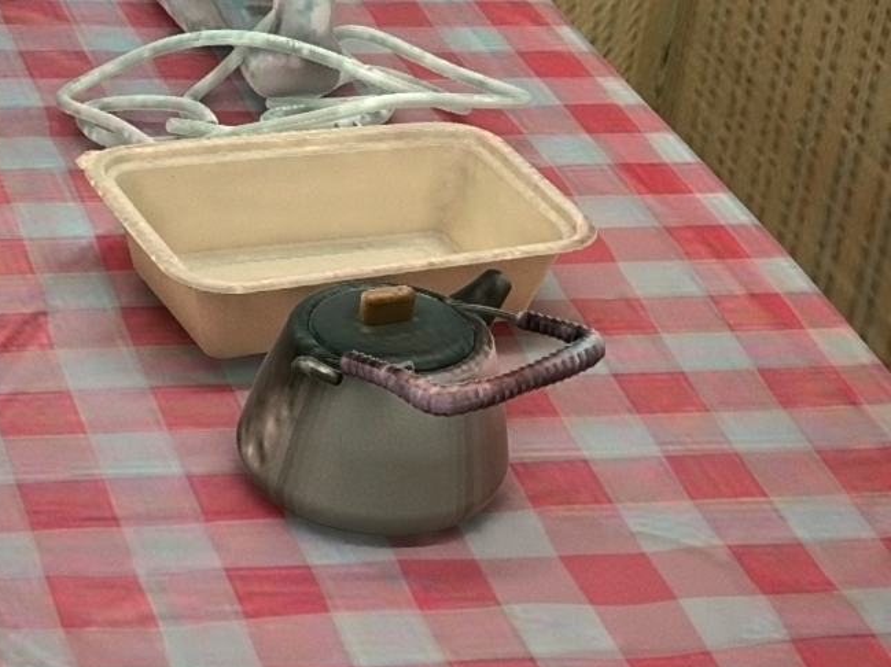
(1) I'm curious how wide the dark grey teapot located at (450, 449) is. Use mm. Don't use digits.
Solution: ninety-six millimetres
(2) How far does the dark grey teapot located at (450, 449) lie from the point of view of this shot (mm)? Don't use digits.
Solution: one thousand four millimetres
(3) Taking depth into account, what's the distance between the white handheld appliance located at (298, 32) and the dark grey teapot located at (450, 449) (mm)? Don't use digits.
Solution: three hundred forty-one millimetres
